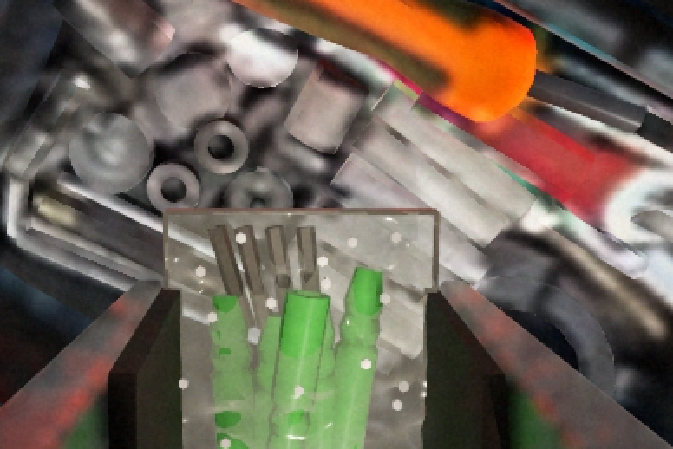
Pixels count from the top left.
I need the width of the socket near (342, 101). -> approx. 1.0 cm
